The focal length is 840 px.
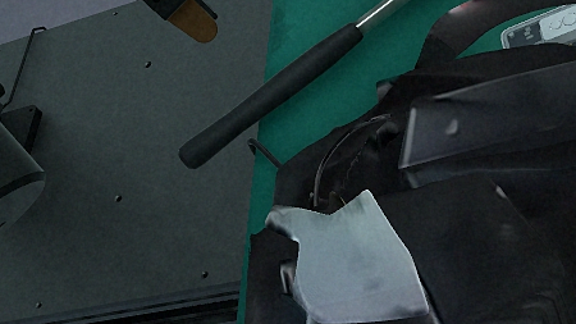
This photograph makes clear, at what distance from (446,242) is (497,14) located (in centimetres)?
16.1

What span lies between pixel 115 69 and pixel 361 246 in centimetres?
94.5

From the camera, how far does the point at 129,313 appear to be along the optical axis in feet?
3.397

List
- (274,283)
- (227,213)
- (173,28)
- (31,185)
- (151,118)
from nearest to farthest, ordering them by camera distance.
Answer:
(31,185) → (274,283) → (227,213) → (151,118) → (173,28)

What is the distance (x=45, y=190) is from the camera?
3.896 ft

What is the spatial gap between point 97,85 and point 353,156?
0.846m

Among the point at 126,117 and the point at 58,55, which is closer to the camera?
the point at 126,117

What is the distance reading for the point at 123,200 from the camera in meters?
1.104

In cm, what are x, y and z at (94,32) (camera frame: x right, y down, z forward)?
(-30.7, -20.5, 135.1)

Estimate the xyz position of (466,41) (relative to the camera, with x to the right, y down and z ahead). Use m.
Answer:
(0.110, -0.074, 0.512)

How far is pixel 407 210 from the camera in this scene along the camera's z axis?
41.1 centimetres

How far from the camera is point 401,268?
0.368m

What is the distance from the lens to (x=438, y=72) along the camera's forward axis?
1.570ft

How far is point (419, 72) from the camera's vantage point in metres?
0.488

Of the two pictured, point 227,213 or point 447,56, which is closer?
point 447,56

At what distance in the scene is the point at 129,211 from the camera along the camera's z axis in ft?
3.565

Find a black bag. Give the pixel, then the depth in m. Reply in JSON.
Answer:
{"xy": [558, 202], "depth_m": 0.394}

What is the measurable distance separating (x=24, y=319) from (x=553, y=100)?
82.9 cm
